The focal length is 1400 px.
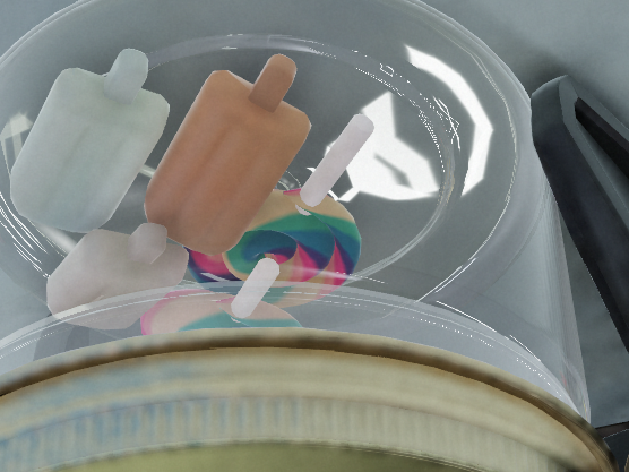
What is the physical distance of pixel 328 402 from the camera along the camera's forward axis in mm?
129

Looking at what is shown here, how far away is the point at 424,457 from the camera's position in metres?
0.129

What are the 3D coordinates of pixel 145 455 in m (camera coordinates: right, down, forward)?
(-0.015, 0.020, 0.127)

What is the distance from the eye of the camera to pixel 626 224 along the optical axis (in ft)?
0.566

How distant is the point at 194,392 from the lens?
12.9cm

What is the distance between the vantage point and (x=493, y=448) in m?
0.134

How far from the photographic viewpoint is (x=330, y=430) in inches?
5.01

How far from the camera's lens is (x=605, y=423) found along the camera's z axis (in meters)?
0.259

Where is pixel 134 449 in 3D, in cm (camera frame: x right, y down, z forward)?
(-1.6, 1.9, 12.7)

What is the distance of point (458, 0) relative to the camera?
0.177 meters

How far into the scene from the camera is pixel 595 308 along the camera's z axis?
0.230 m
